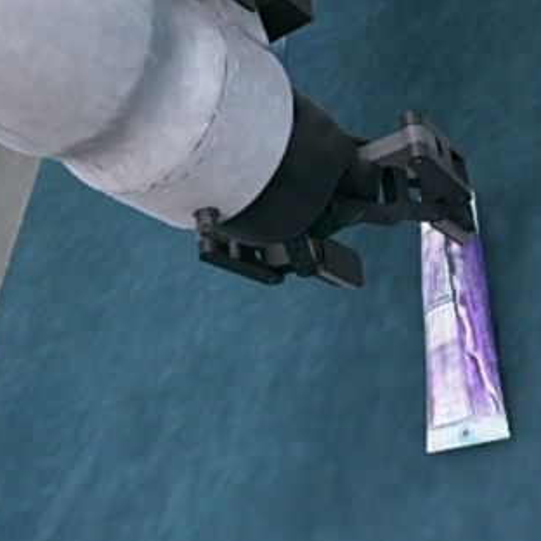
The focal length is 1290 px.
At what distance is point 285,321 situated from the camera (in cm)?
83.6

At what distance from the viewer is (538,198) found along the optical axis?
75.0cm

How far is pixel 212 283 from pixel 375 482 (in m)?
0.244

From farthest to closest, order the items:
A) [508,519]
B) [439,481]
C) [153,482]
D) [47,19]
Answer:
1. [153,482]
2. [439,481]
3. [508,519]
4. [47,19]

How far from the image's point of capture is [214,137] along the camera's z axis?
51.7 cm

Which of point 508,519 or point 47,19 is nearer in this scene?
point 47,19

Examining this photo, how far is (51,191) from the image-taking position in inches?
44.15

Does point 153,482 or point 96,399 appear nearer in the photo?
point 153,482

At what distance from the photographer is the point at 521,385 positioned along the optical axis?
0.684m

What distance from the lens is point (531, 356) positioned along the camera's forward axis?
691 millimetres

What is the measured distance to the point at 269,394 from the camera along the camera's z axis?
80.9 centimetres

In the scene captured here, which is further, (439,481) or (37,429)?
(37,429)

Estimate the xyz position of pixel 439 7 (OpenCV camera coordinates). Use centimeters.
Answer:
(11.9, -18.5, 91.0)

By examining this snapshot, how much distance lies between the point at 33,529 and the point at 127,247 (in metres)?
0.231

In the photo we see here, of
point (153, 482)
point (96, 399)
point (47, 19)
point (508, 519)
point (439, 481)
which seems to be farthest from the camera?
point (96, 399)

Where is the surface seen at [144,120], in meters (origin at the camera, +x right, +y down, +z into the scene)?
(-0.048, -0.057, 0.498)

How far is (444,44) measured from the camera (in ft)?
2.900

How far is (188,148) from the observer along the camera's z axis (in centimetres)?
51.2

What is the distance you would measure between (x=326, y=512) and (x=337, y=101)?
0.329 metres

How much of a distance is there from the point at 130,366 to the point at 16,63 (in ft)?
1.596

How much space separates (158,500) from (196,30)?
0.395m

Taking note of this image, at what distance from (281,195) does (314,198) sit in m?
0.020

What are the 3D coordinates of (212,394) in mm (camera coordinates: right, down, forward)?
(-38, 81, 844)
